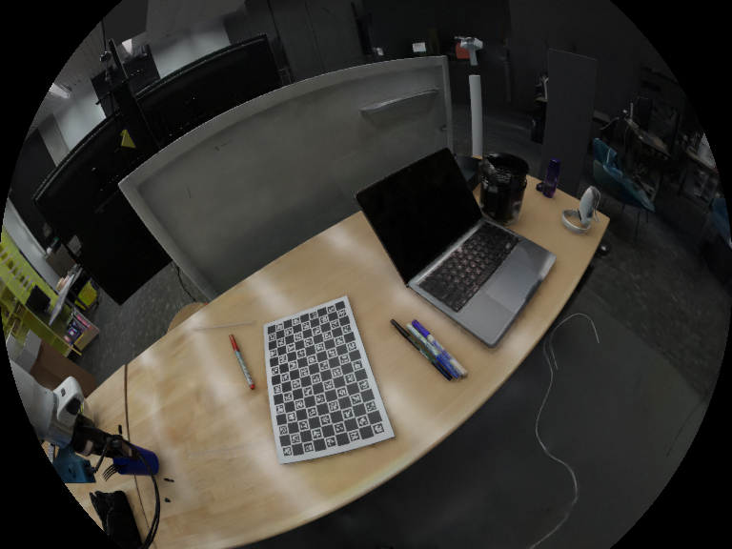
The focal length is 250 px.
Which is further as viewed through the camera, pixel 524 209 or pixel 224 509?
pixel 524 209

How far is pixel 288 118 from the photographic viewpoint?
61.0 centimetres

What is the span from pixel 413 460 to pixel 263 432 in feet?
0.87

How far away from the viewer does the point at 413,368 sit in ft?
1.35

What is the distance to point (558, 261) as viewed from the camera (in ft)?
1.59

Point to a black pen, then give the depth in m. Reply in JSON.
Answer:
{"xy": [422, 350], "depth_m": 0.419}

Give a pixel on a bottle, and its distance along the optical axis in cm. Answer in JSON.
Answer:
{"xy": [554, 170], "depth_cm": 57.0}

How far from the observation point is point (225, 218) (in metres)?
0.67

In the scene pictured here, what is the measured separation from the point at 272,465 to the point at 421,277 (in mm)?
464

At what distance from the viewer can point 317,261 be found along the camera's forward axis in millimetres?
642

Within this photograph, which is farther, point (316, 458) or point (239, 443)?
point (239, 443)

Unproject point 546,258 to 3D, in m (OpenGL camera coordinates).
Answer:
(0.413, 0.036, -0.477)

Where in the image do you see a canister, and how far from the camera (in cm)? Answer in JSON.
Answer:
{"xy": [506, 196], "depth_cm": 53.0}

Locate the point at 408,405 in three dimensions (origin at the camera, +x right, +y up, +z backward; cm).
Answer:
(6.9, -21.2, -36.9)

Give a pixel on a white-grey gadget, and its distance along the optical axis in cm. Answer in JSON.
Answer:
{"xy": [588, 206], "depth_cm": 48.3}

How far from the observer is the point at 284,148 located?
2.163 ft

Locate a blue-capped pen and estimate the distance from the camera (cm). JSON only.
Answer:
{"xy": [445, 364], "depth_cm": 39.0}

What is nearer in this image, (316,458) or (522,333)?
(316,458)

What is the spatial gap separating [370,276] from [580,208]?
62.2 centimetres

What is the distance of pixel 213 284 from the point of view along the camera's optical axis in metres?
0.76

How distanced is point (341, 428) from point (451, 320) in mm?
276

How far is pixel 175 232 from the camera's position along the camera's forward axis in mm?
589
